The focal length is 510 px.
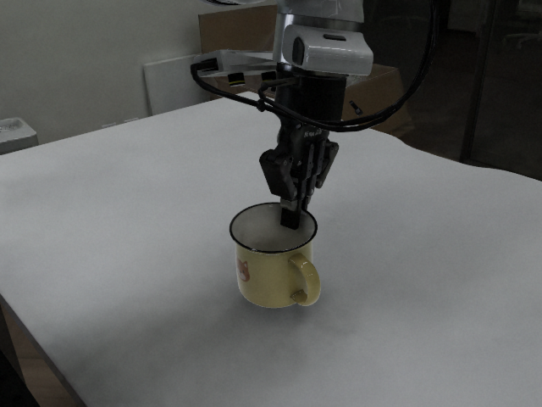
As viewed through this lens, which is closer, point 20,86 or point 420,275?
point 420,275

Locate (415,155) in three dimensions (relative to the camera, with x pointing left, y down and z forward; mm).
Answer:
(-283, -94, 1005)

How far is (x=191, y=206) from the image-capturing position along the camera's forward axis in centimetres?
82.6

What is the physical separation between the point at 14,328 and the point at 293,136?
1490 mm

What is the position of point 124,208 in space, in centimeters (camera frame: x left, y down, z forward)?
(23.5, 0.7, 82.2)

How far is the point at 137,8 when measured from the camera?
2.223 metres

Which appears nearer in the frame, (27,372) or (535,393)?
(535,393)

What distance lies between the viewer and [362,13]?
50.1 cm

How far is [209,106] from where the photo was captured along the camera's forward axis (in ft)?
4.225

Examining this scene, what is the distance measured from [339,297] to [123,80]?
6.381ft

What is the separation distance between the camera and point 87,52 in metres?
2.143

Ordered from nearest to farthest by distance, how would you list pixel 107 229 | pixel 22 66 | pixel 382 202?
pixel 107 229, pixel 382 202, pixel 22 66

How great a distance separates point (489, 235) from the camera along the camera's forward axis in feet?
2.443

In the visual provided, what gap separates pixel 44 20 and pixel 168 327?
5.960 feet

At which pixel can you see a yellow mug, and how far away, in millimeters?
(274, 254), 524 millimeters

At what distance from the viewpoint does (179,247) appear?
72.1cm

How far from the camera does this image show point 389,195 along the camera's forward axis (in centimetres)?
85.7

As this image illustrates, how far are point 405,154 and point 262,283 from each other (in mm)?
566
